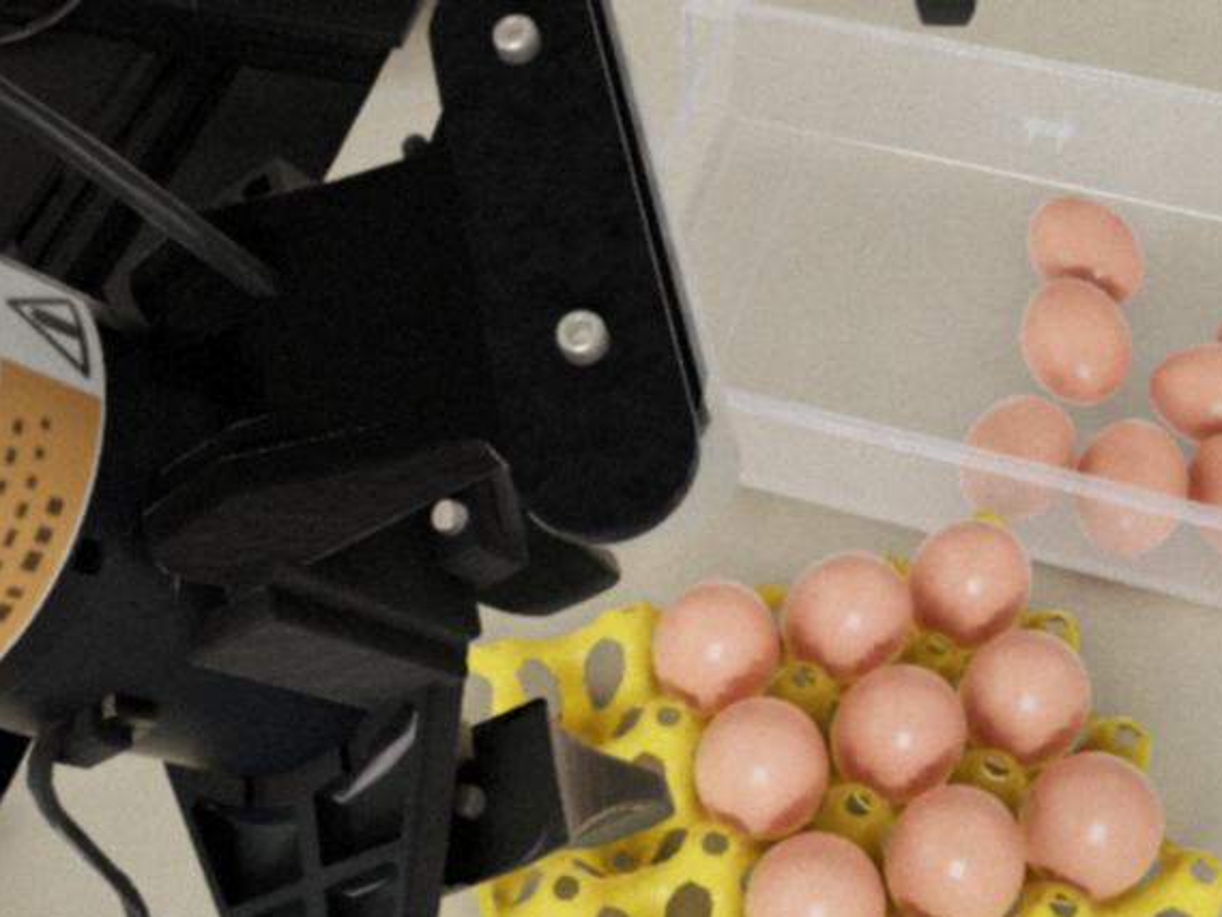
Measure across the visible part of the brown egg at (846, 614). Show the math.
Physical size ~ 4.2 cm
Endpoints: (792, 588), (905, 642)
Size in pixels = sqrt((905 - 792)**2 + (642 - 588)**2) = 125 px
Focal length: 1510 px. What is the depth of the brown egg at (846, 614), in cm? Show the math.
Depth = focal length * physical size / size in pixels = 1510 * 4.2 / 125 = 50.7 cm
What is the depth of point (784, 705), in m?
0.48
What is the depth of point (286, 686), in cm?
20.3
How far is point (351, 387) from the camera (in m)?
0.17
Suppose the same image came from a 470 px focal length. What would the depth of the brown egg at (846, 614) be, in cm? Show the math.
Depth = focal length * physical size / size in pixels = 470 * 4.2 / 125 = 15.8 cm
